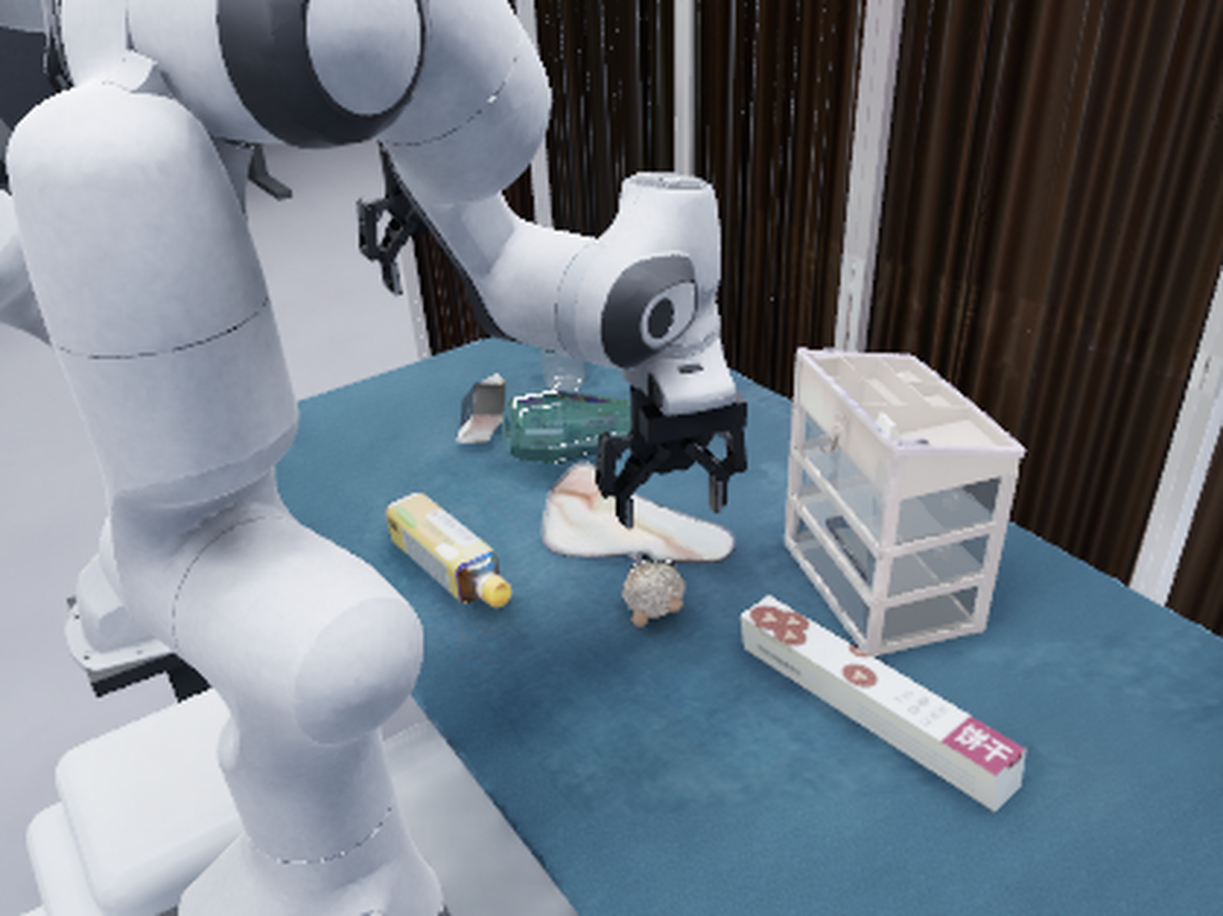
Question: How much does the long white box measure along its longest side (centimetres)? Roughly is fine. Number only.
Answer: 30

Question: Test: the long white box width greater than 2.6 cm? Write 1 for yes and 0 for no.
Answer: 1

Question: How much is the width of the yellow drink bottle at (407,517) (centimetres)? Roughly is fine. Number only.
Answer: 7

